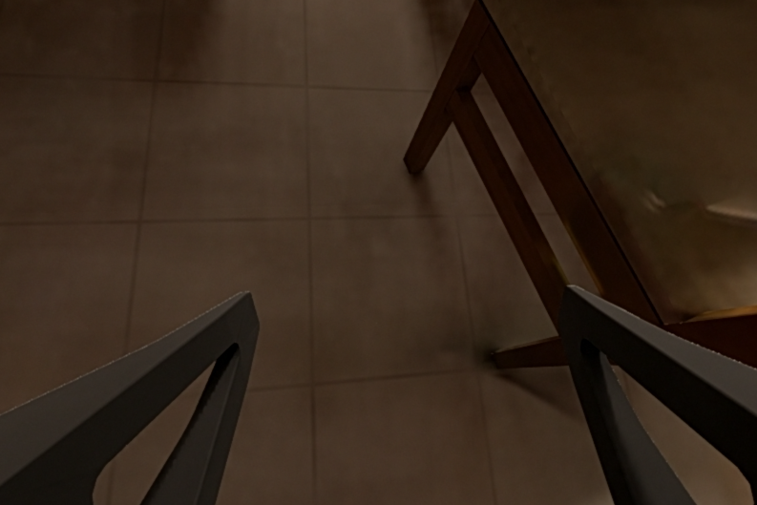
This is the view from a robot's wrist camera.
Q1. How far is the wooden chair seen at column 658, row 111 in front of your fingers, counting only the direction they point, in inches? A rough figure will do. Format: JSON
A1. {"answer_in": 12}

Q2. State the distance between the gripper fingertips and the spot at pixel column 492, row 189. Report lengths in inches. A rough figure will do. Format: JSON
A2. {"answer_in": 17}

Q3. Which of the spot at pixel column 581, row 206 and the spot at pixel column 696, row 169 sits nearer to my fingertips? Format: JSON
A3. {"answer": "spot at pixel column 581, row 206"}

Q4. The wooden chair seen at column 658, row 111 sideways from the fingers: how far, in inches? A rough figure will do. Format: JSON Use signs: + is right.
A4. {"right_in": 10}

